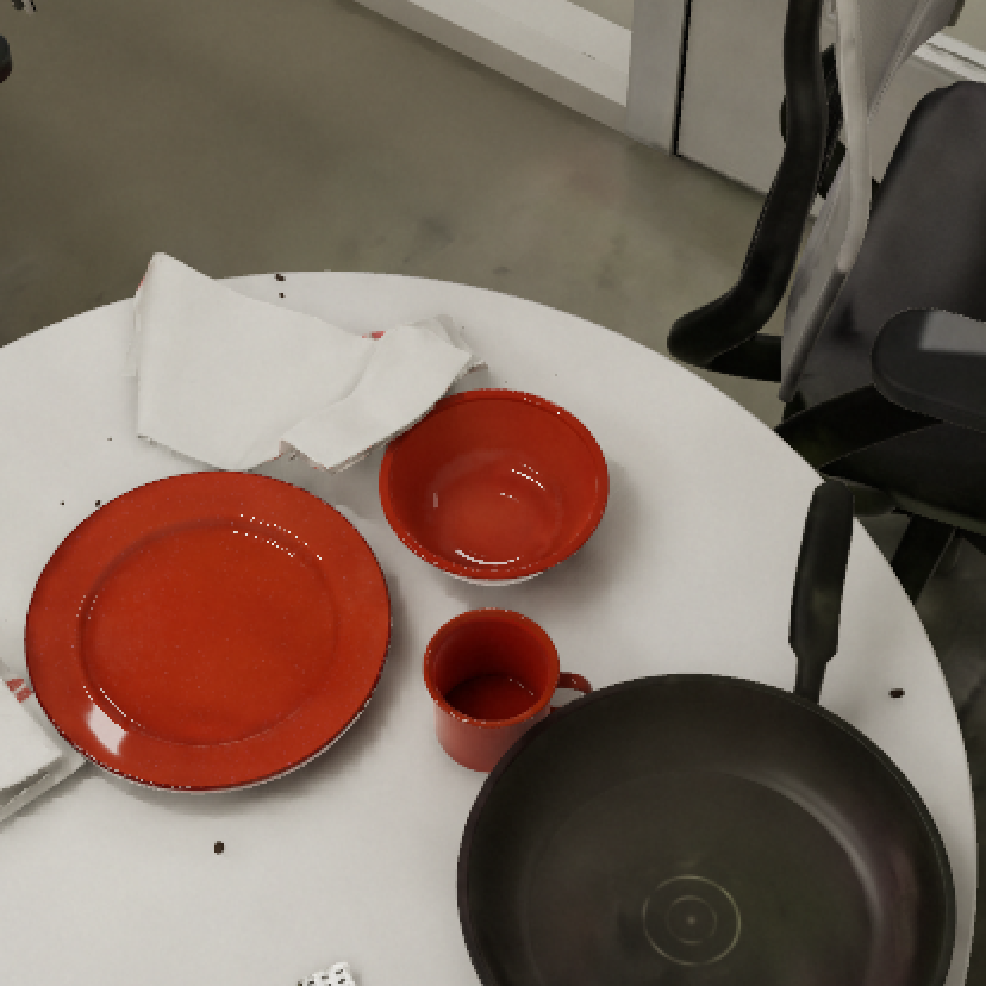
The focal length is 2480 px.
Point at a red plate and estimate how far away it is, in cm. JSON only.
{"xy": [177, 665], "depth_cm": 177.0}
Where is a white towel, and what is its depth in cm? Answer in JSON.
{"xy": [317, 375], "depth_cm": 188.4}
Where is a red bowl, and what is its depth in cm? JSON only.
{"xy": [494, 475], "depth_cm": 185.7}
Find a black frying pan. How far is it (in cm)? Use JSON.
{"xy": [699, 837], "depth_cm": 167.8}
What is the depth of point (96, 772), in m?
1.74
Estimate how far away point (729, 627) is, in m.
1.78
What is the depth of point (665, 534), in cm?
182.4
